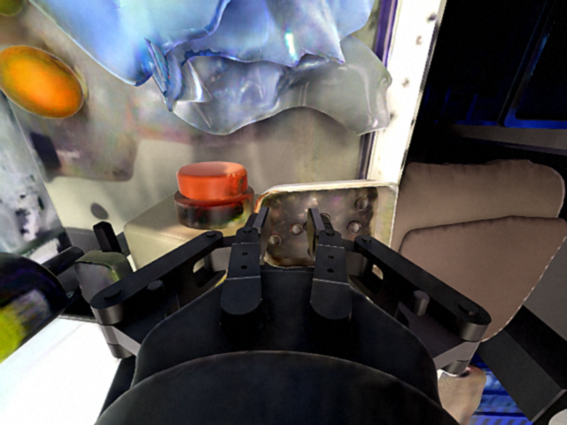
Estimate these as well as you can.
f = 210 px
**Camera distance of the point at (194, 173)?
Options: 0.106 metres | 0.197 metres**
0.197 metres

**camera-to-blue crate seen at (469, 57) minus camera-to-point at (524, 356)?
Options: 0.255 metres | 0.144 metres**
0.144 metres

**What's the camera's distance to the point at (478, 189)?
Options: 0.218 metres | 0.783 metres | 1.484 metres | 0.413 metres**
0.413 metres

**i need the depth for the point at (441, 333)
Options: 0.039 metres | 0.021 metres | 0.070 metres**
0.070 metres

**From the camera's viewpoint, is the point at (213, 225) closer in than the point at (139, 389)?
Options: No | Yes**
No

